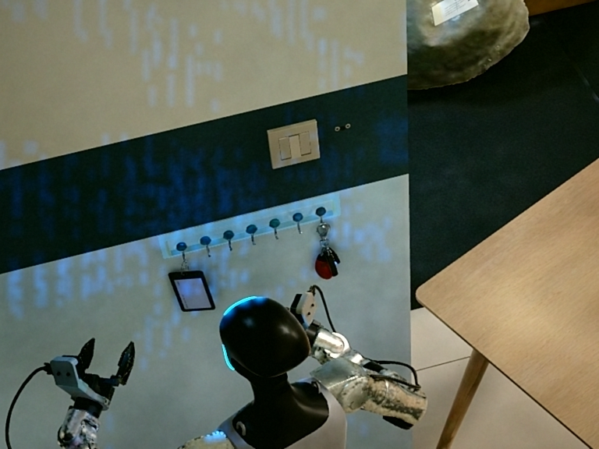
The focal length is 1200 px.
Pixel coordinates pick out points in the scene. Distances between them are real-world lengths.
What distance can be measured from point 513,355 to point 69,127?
38.34 inches

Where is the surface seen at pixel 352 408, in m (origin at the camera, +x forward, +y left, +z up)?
(1.984, -0.087, -0.304)

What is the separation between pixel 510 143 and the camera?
3775 mm

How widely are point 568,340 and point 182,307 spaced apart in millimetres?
751

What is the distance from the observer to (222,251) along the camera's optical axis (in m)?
2.23

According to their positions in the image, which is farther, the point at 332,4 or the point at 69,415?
the point at 69,415

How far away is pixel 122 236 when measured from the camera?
2.14 m

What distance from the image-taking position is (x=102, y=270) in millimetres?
2186

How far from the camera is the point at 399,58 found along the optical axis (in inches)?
78.66

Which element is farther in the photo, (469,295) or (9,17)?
(469,295)

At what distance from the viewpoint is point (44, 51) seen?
180.9 cm

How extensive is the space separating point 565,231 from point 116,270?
95.6 cm

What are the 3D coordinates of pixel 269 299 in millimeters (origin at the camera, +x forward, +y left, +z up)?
(1850, 46, -116)

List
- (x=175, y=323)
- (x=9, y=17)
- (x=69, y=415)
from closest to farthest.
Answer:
1. (x=9, y=17)
2. (x=69, y=415)
3. (x=175, y=323)

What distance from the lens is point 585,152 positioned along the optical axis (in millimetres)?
3723

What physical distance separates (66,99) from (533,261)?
107.3cm

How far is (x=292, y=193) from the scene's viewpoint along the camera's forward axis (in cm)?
216.7

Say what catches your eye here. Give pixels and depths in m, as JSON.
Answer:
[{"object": "badge holder", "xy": [191, 291], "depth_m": 2.263}]
